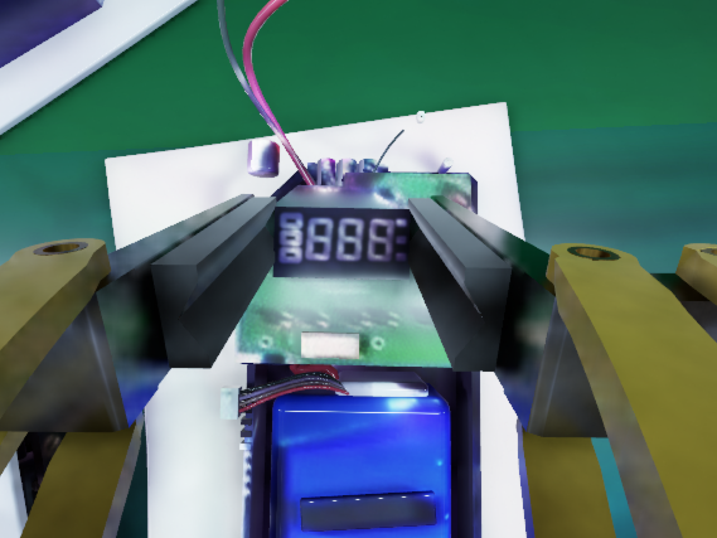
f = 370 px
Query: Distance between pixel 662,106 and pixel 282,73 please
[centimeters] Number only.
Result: 20.5
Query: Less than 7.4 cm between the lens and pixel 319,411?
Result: nope
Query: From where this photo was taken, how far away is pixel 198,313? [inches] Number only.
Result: 2.7
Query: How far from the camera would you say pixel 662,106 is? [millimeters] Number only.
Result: 201
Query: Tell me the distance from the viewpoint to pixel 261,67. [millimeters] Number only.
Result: 200
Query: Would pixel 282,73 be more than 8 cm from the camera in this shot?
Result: yep
